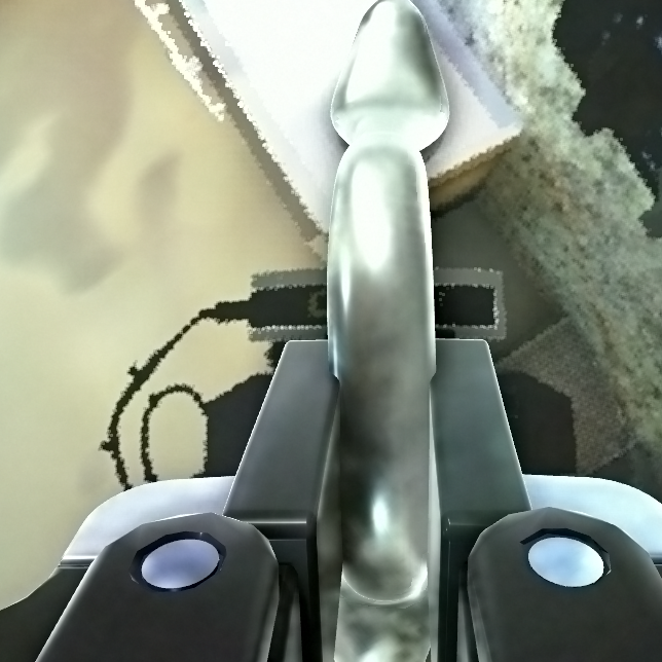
1. Would you say the spot at (242, 427) sits under 49 mm away from the camera? Reply YES or NO.
NO
2. Kindly provide the distance between the spot at (211, 80) and the spot at (277, 624). (in millimetres) Leave out the unit.
87
3. What's the distance from my viewpoint to the spot at (313, 125)? (in millimetres) Leave out the unit.
114
